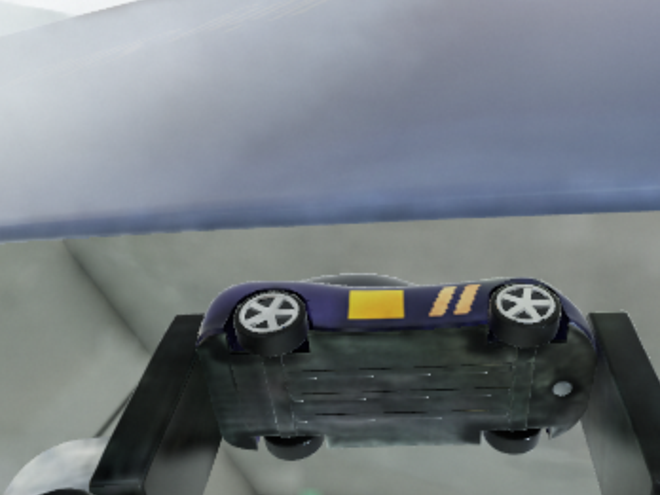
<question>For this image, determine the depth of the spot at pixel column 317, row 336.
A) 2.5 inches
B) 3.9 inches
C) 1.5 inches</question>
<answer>B</answer>
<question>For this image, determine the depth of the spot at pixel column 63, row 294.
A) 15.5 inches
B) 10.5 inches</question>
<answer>B</answer>
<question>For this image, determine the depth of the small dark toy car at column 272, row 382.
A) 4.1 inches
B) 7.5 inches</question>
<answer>A</answer>
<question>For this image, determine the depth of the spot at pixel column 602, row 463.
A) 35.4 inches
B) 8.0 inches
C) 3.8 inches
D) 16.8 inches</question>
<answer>C</answer>
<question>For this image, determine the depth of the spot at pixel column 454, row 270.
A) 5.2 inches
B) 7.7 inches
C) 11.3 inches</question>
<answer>B</answer>
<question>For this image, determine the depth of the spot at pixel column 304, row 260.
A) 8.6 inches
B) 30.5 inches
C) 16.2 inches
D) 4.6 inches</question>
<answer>A</answer>
